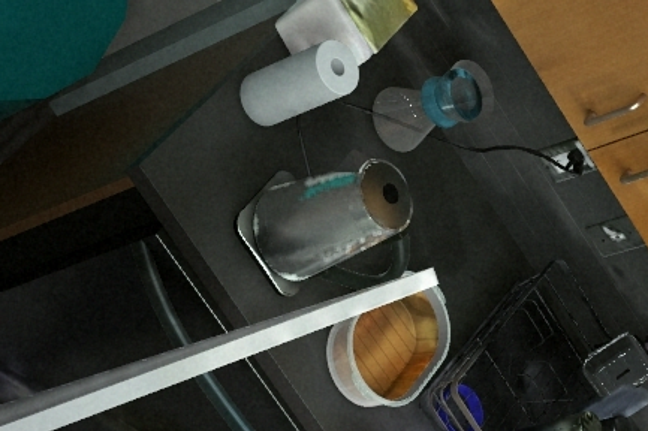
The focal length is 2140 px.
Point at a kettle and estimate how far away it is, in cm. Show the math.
Location: (301, 219)
Opposite edges: (252, 213), (408, 223)
Apparent size = √((408 - 252)² + (223 - 213)²) = 156 px
Actual size ≈ 25.6 cm
Depth = focal length × actual size / apparent size = 2140 × 25.6 / 156 = 351.2 cm
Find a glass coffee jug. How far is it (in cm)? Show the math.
Location: (392, 112)
Opposite edges: (375, 128), (490, 84)
Apparent size = √((490 - 375)² + (128 - 84)²) = 123 px
Actual size ≈ 20.9 cm
Depth = focal length × actual size / apparent size = 2140 × 20.9 / 123 = 363.6 cm
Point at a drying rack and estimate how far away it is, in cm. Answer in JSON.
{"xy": [540, 380], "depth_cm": 379.8}
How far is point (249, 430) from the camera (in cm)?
340.7
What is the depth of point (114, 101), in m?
4.002
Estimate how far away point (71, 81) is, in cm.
369.4
